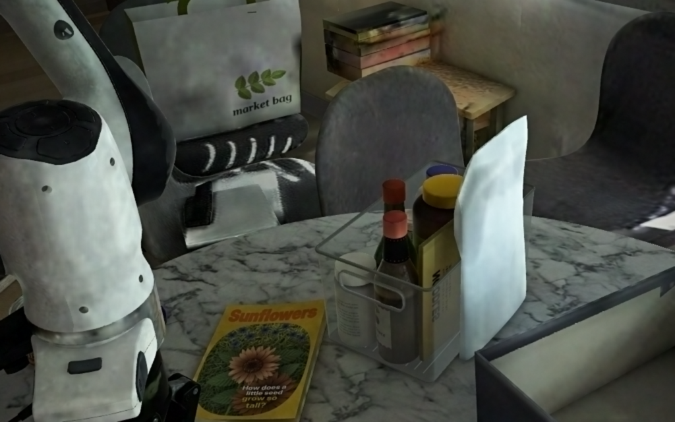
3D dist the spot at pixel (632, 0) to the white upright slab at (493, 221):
131 centimeters
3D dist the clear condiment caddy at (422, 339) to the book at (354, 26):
176 centimeters
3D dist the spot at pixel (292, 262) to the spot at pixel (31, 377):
35 centimeters
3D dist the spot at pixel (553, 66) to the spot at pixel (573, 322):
157 centimeters
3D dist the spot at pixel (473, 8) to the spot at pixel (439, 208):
165 centimeters
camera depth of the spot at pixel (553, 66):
213 centimeters
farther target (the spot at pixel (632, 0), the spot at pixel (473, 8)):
the spot at pixel (473, 8)
